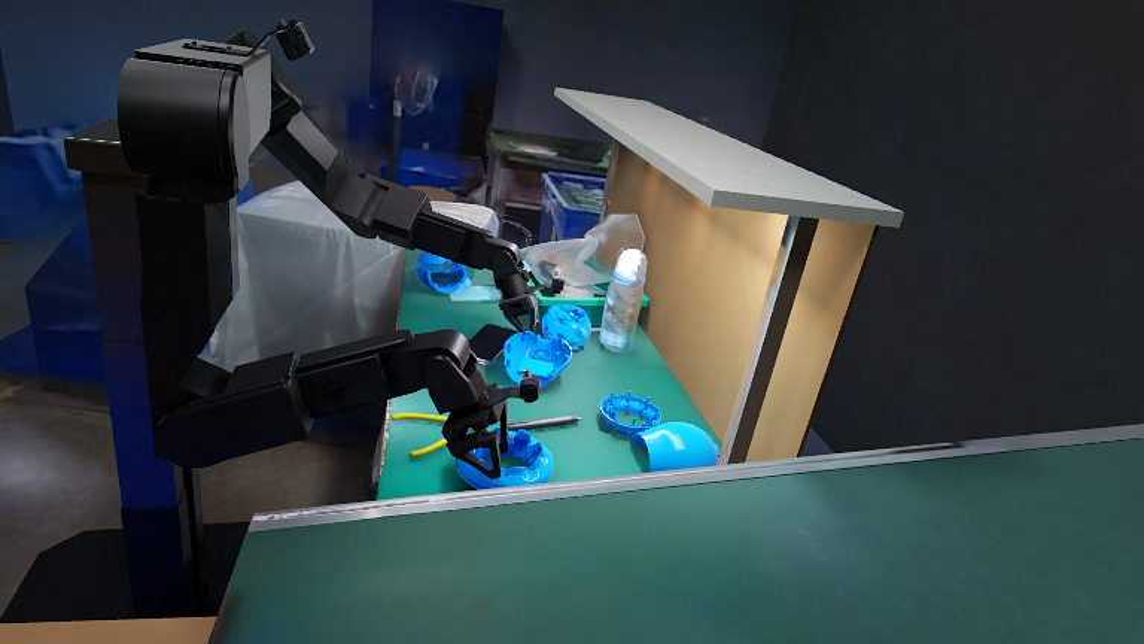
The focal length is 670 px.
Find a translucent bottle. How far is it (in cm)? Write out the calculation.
Pixel: (624, 304)
Edges: (613, 351), (626, 286)
Span in pixels = √((626 - 613)² + (351 - 286)²) = 66 px
Real span ≈ 15.2 cm
Depth = focal length · real span / span in pixels = 670 · 15.2 / 66 = 154.3 cm
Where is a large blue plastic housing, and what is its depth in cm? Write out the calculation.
Pixel: (525, 354)
Edges: (504, 355), (568, 363)
Span in pixels = √((568 - 504)² + (363 - 355)²) = 64 px
Real span ≈ 13.0 cm
Depth = focal length · real span / span in pixels = 670 · 13.0 / 64 = 136.1 cm
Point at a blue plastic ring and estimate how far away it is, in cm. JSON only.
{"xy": [645, 412], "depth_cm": 125.0}
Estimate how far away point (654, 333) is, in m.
1.563
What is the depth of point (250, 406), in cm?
81.1
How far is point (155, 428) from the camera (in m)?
0.812
